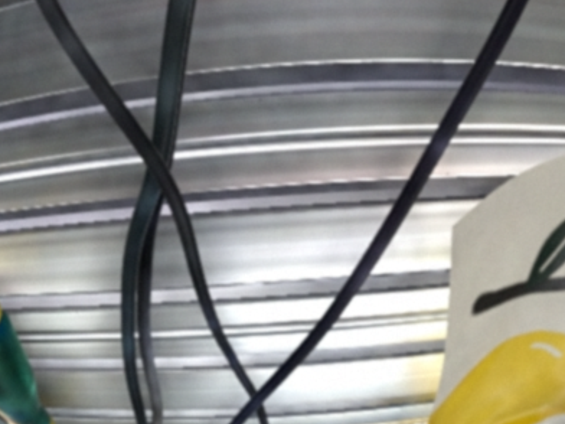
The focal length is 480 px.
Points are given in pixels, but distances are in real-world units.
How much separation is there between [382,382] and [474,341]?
0.058 m

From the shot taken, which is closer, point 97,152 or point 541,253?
point 97,152

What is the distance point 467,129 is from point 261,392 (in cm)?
13.4

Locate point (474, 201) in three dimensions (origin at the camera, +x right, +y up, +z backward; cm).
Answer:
(6.9, 0.5, -16.3)

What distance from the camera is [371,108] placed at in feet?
0.469

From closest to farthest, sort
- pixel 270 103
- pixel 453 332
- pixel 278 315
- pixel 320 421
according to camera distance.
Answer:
pixel 270 103, pixel 453 332, pixel 278 315, pixel 320 421

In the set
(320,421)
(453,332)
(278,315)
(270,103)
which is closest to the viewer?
(270,103)

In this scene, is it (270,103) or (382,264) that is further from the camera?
(382,264)

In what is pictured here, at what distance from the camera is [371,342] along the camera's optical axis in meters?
0.197

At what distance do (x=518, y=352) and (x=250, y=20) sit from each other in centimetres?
18.6

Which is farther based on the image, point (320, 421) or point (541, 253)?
point (320, 421)

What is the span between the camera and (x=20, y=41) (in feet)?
0.399

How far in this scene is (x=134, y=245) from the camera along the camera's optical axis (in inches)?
5.67

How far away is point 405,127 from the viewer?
147 mm

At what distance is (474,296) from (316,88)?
9.0cm

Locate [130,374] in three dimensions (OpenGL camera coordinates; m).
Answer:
(-0.062, -0.067, -0.181)

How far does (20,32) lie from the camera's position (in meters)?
0.120

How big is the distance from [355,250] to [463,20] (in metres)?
0.087

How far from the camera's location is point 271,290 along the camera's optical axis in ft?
0.616

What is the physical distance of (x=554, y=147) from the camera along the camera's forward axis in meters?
0.153

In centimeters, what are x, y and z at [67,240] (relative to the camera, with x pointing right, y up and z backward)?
(-7.8, -0.9, -16.0)

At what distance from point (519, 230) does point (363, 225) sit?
0.059 metres

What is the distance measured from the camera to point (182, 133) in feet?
0.469
